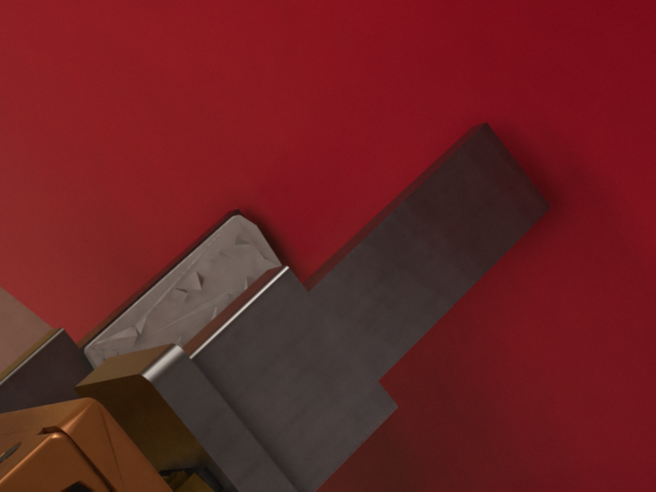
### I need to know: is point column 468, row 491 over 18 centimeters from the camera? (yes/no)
Yes.

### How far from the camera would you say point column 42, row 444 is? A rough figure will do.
Around 28 centimeters.

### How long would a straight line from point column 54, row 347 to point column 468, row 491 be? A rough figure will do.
Around 8 centimeters.

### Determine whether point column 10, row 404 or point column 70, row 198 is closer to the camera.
Point column 10, row 404.

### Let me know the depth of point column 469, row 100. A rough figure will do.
Around 37 centimeters.

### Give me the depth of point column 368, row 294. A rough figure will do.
Around 33 centimeters.

